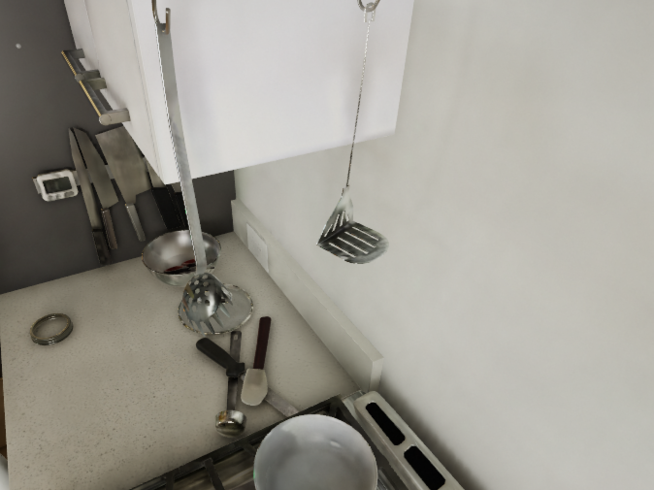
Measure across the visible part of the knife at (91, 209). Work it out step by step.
Physical size ≈ 34.8 cm
Edge pixels: (70, 129), (106, 264)
Size in pixels = √((106 − 70)² + (264 − 129)²) = 140 px
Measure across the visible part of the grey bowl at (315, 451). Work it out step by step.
Physical size ≈ 18.0 cm
Edge pixels: (253, 477), (377, 477)
Size in pixels = 377 − 253 = 124 px
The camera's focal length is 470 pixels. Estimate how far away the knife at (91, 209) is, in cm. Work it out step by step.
Distance = focal length × physical size ÷ size in pixels = 470 × 34.8 ÷ 140 = 116.8 cm
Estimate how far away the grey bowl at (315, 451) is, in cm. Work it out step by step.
Distance = focal length × physical size ÷ size in pixels = 470 × 18.0 ÷ 124 = 68.2 cm
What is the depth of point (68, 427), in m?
0.858
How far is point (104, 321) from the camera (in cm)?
107.7
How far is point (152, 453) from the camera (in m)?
0.815
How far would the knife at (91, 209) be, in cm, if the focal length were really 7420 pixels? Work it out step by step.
Distance = focal length × physical size ÷ size in pixels = 7420 × 34.8 ÷ 140 = 1844.4 cm
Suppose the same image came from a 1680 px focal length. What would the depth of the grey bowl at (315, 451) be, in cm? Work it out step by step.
Distance = focal length × physical size ÷ size in pixels = 1680 × 18.0 ÷ 124 = 243.9 cm
